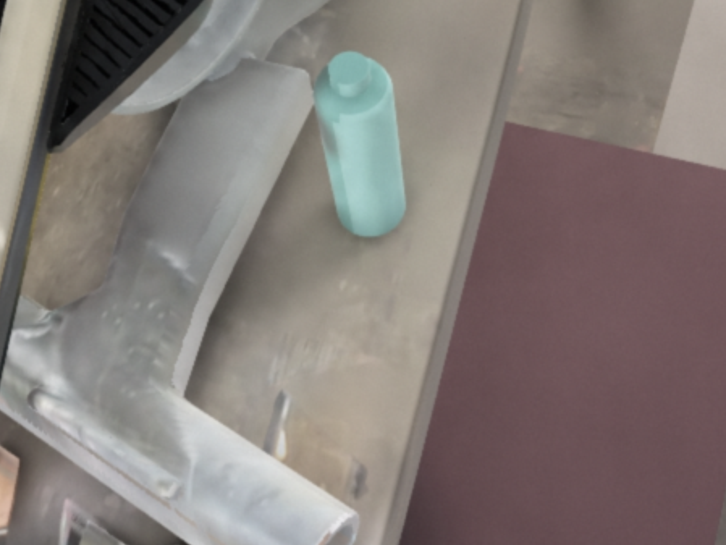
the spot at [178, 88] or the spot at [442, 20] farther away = The spot at [442, 20].
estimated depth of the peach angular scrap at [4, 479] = 573 mm.
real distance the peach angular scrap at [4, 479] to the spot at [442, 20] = 345 mm.
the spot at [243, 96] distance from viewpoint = 615 mm.
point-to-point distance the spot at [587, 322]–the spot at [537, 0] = 595 mm.
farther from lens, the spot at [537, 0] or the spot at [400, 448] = The spot at [537, 0].
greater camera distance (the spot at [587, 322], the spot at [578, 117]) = The spot at [578, 117].
